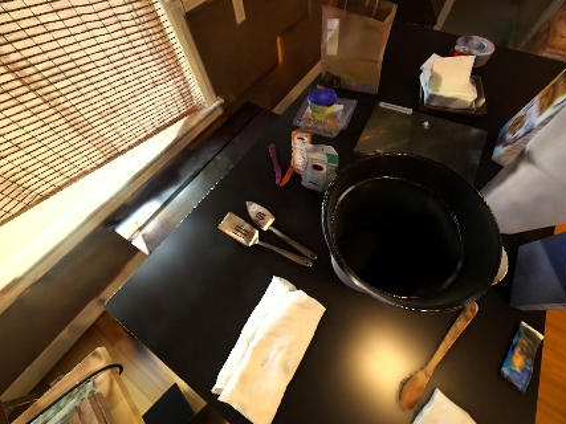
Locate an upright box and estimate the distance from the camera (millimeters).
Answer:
(548,284), 420 millimeters

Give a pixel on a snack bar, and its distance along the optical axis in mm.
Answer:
[525, 338], 441 mm

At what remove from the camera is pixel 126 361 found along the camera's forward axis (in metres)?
1.19

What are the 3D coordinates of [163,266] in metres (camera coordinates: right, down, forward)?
(-0.325, 0.153, 0.611)

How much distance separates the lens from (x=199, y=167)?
115.8 cm

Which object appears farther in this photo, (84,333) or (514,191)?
(84,333)

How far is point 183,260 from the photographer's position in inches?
24.17

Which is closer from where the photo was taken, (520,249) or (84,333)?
(520,249)

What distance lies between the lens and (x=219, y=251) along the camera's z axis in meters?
0.62

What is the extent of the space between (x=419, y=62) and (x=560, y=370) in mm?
1675

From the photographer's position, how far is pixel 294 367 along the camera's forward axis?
0.45 meters

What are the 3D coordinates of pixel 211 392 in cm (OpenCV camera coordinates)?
(-15.3, 39.6, 47.4)

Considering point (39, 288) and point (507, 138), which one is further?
point (39, 288)

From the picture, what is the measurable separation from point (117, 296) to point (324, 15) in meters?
1.05

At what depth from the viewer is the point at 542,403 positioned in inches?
36.47

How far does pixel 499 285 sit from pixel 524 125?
19.23 inches

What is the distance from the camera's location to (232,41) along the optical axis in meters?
1.17

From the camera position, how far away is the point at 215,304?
555 millimetres

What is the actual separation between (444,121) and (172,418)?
5.477 ft

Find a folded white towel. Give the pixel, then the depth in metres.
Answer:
(244,376), 0.431 metres

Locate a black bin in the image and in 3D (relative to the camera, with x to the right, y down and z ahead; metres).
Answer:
[434, 251], at (0.316, 0.082, 0.418)
